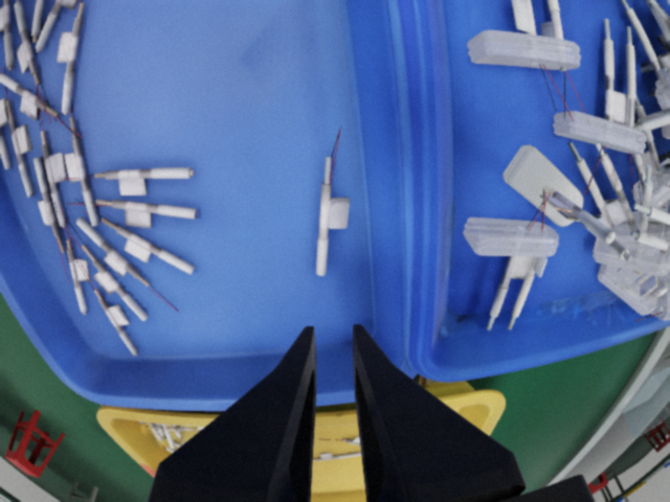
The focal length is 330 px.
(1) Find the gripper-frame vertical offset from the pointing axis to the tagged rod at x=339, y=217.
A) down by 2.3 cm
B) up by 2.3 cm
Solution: B)
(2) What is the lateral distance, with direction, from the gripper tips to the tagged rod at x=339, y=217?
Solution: Right by 0.4 cm.
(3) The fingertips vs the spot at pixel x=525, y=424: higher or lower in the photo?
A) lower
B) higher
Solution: B)
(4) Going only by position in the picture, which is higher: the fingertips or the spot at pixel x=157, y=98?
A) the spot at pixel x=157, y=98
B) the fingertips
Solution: A)
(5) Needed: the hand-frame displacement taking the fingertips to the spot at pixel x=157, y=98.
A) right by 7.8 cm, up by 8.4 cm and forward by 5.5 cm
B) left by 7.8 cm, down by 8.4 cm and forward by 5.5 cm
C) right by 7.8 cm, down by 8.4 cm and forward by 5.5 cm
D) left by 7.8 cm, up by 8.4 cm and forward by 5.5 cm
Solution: D)
